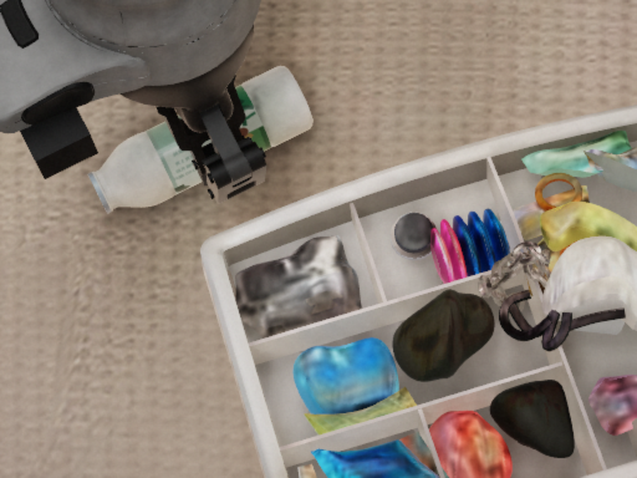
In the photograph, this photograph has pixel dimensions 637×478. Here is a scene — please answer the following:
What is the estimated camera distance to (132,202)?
43.27 inches

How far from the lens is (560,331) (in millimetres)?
853

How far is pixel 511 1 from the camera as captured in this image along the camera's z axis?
1.144m

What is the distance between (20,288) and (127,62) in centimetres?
27.3

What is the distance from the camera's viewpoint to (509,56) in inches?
44.71

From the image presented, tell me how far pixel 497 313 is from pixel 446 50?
0.870 ft

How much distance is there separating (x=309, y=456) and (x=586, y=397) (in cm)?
11.5

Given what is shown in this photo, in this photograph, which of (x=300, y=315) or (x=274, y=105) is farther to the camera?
(x=274, y=105)

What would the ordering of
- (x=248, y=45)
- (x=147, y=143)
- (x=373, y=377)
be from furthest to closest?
(x=147, y=143) → (x=248, y=45) → (x=373, y=377)

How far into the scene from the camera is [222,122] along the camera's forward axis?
96.9 cm

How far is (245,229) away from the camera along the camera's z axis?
897 mm

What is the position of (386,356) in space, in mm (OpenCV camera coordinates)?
(27, 47, 874)

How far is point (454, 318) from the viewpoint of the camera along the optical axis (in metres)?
0.853

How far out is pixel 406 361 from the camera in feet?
2.830

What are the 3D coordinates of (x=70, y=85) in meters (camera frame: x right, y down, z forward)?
(-0.099, -0.061, 0.878)

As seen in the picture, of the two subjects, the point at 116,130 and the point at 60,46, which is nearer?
the point at 60,46

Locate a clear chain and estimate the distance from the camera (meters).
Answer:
(499,270), 0.867 meters

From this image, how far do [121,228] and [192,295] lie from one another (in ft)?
0.168
